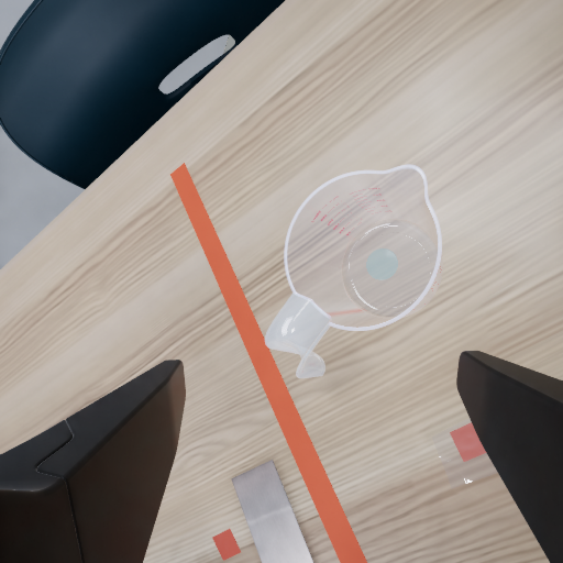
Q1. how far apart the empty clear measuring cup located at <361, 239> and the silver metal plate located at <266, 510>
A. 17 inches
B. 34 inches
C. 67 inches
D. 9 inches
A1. D. 9 inches

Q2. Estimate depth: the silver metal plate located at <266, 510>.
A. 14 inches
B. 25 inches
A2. A. 14 inches

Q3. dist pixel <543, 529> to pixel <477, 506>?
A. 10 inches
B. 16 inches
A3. A. 10 inches

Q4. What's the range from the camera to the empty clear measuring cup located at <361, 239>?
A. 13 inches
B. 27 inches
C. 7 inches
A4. A. 13 inches

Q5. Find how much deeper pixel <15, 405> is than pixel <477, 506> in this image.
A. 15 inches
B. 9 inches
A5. B. 9 inches

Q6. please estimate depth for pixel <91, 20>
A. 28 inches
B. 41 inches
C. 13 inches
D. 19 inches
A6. D. 19 inches

